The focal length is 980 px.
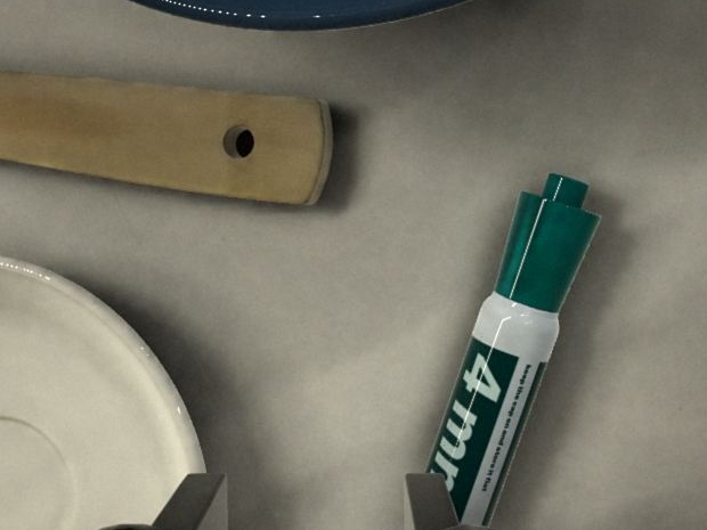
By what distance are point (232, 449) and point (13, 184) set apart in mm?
87

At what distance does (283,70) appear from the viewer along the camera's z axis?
0.761 feet

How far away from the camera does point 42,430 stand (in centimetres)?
24.5

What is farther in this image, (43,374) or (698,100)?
(43,374)

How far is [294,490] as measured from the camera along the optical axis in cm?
23.7

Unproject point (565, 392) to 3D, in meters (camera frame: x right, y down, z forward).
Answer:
(0.048, 0.029, 0.221)

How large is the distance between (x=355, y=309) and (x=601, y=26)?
84mm

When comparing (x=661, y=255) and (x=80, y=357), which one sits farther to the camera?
(x=80, y=357)

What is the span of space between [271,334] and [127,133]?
0.192 ft

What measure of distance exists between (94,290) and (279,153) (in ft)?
0.204

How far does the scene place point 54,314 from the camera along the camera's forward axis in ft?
0.775

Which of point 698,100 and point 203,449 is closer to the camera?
point 698,100

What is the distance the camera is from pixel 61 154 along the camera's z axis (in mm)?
237

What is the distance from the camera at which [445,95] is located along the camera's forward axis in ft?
0.733

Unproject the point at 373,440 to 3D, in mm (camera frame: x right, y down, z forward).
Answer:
(5, 41, 232)

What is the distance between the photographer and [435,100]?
22.4cm

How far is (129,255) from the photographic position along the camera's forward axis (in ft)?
0.800
